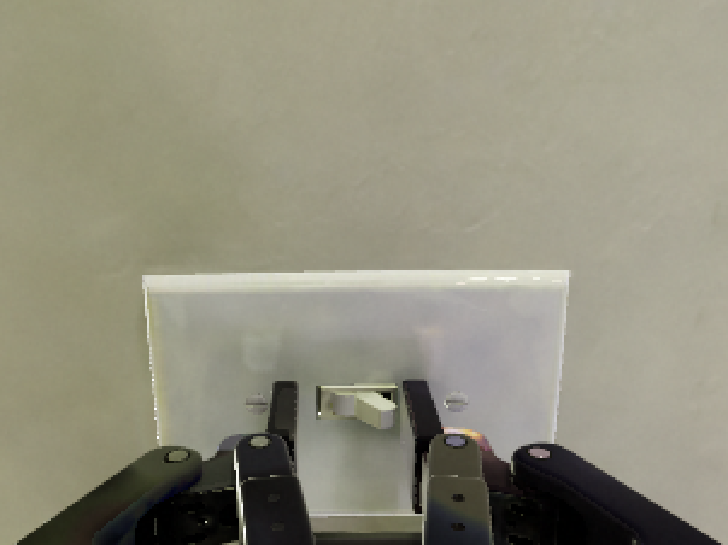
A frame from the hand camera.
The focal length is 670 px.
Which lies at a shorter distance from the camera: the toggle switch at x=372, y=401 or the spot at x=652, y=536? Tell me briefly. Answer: Pretty sure it's the spot at x=652, y=536.
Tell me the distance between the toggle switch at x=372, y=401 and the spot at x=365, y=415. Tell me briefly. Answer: ~0.5 cm
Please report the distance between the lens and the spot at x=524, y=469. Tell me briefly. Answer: 14.4 cm.
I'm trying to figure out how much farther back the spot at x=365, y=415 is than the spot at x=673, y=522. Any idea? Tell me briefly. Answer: by 7.2 cm
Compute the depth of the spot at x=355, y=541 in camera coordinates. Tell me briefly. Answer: Roughly 12.0 cm.
